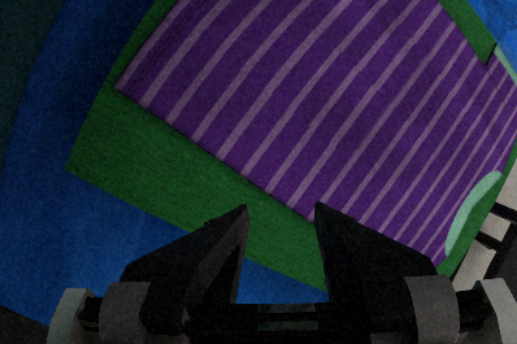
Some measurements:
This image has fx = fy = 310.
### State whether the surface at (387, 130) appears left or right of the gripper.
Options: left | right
right

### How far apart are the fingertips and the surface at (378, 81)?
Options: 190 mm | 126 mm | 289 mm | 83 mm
190 mm

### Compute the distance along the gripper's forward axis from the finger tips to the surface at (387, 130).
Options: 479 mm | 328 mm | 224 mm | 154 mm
154 mm

